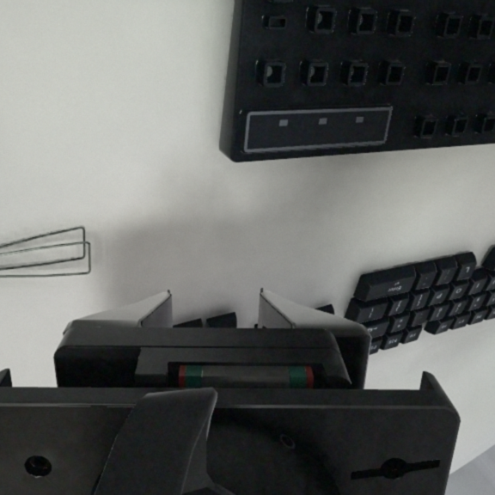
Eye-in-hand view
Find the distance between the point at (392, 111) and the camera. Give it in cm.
Approximately 24.1 cm.

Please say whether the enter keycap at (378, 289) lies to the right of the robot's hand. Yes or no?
Yes.

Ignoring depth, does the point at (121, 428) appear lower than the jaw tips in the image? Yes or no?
Yes.

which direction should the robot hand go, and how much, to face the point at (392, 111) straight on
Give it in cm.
Right 7.7 cm; up 6.7 cm.

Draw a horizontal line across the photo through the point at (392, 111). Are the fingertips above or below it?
Below.

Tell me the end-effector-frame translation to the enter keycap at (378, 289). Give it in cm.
Right 10.4 cm; down 5.2 cm; forward 12.1 cm.

